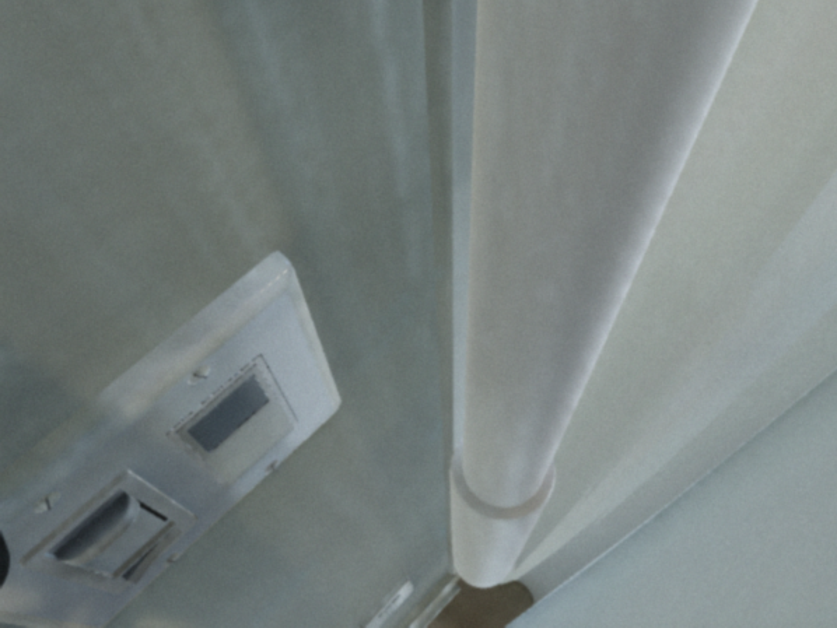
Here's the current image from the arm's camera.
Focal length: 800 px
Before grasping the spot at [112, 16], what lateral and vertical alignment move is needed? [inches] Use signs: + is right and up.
(-2.0, +1.1)
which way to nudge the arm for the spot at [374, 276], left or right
left
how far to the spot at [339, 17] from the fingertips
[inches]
4.3
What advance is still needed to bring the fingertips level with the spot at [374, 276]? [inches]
6.6
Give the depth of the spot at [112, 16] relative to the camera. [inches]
5.0
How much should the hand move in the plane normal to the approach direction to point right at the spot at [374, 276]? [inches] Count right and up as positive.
(-0.9, -3.1)
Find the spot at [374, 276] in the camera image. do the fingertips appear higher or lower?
lower
